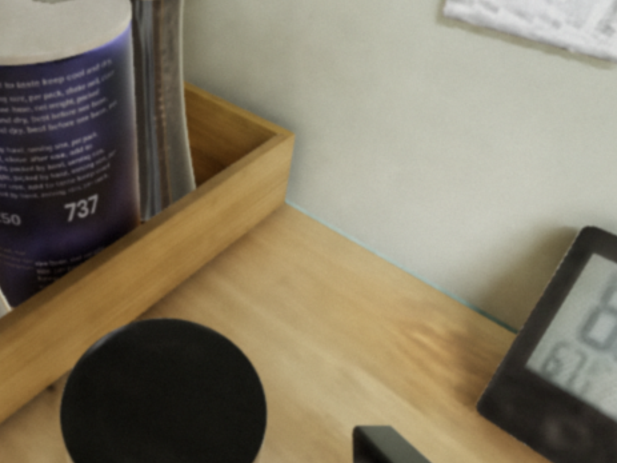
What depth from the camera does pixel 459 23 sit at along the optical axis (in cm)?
26.2

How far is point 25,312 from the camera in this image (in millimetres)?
215

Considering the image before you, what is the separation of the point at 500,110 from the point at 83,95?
179mm

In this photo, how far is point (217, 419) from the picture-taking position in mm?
140

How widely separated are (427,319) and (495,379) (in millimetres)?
56

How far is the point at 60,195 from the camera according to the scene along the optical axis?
0.720ft

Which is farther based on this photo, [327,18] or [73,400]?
[327,18]

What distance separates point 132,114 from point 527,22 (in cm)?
16.0

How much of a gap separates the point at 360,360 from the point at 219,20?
203mm

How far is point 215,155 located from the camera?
375 millimetres

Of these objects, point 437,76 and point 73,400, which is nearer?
point 73,400

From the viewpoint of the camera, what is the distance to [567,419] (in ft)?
0.859

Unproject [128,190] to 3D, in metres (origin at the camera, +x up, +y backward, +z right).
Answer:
(0.018, -0.253, -0.082)

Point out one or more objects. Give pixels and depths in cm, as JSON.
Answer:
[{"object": "small black timer", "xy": [608, 348], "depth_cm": 25.9}]

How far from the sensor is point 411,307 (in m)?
0.326

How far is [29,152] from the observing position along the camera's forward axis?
0.658 ft

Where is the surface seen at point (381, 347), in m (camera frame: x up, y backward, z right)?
(-0.055, -0.304, 0.031)

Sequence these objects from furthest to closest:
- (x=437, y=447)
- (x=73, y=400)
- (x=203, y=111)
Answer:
(x=203, y=111)
(x=437, y=447)
(x=73, y=400)
